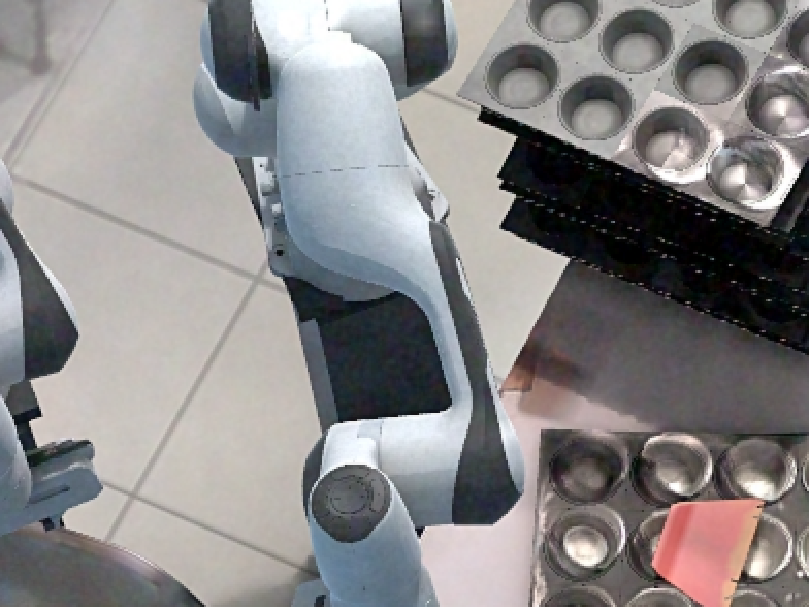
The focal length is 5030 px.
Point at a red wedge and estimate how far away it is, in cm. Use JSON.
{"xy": [721, 550], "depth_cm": 483.8}
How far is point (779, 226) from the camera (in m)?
4.721
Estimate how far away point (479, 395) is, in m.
4.262
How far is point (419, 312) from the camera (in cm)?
503.4
